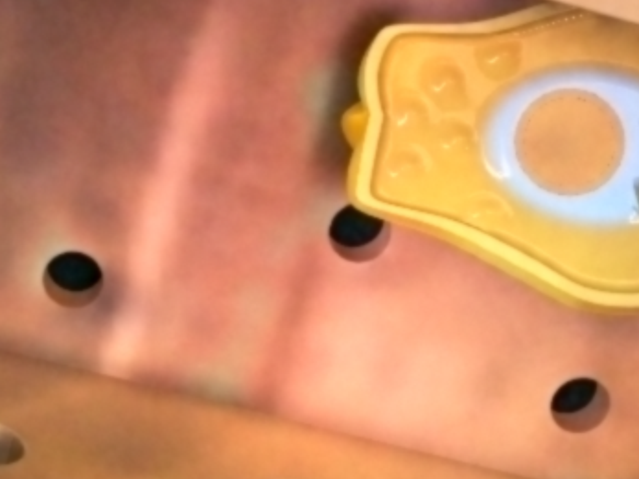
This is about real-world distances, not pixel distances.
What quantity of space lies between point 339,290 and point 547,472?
0.176 feet

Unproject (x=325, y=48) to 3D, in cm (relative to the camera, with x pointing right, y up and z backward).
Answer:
(0.1, 3.2, -25.6)

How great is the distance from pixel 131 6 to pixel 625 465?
0.124m

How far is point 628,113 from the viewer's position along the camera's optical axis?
9.48 inches

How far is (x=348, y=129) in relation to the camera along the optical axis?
0.250m

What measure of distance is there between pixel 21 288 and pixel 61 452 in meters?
0.039

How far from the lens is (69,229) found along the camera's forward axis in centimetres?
26.1

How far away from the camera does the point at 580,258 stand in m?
0.240

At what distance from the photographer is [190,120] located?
0.257 metres

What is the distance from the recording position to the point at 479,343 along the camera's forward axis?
0.275 m

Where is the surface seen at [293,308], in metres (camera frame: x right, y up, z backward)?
(-0.005, -0.012, -0.269)

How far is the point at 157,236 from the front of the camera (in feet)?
0.862

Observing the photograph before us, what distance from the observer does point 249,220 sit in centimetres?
26.3

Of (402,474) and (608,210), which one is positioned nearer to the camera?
(608,210)
